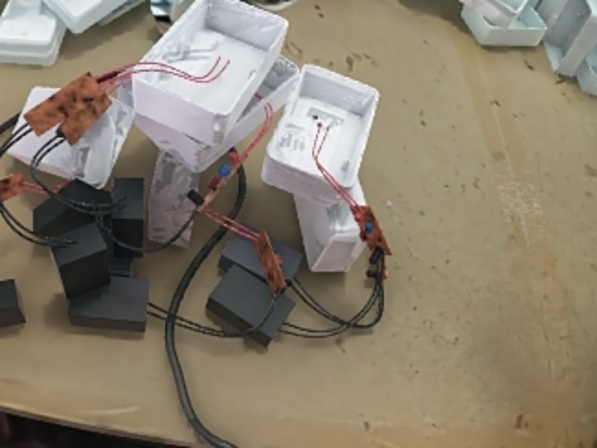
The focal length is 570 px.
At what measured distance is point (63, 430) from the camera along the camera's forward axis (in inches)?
21.09

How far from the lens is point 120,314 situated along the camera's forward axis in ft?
1.027

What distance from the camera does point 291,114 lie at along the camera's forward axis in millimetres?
375

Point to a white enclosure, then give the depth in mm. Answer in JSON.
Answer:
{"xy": [493, 4], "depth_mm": 538}

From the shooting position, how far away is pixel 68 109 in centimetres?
25.5

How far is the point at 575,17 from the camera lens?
0.573m

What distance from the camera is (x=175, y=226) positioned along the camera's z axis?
0.342m

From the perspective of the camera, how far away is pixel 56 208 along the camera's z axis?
314mm
